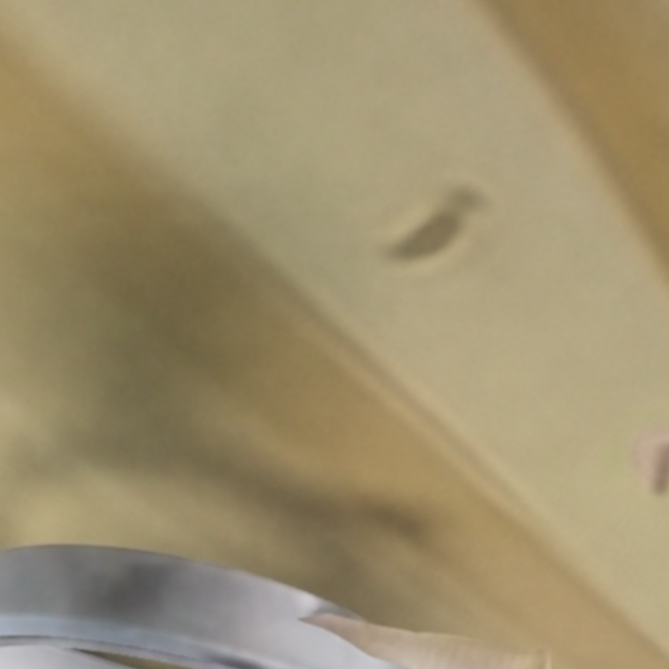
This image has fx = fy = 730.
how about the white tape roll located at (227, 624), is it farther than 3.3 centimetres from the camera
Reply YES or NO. YES
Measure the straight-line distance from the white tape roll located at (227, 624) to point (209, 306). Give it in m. 0.052 metres
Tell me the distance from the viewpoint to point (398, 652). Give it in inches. 3.4 inches
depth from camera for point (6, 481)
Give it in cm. 14.2 centimetres
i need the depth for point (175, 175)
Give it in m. 0.100 metres
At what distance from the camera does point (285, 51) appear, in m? 0.089 metres
